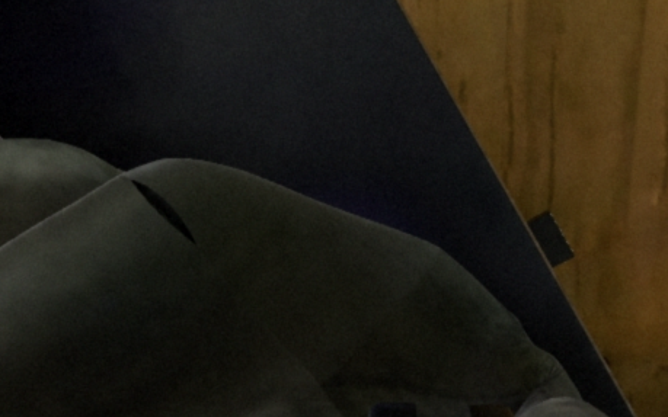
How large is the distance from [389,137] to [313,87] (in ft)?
0.093

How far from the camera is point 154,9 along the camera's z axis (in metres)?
0.219

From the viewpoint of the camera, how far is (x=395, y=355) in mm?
143

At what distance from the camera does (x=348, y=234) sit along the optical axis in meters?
0.143

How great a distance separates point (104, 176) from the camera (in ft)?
0.472

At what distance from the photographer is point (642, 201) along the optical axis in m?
0.894

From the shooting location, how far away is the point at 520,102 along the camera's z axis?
0.907 metres

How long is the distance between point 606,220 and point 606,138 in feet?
0.379

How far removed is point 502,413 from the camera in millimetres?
94

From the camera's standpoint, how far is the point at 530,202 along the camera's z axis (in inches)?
36.64

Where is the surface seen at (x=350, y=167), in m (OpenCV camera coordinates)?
(0.006, -0.013, 0.215)

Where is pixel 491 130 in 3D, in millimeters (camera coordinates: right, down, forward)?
(225, -110, 923)

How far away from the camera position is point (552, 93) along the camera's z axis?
0.894 metres

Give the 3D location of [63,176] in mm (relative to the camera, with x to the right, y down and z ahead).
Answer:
(-54, -6, 143)
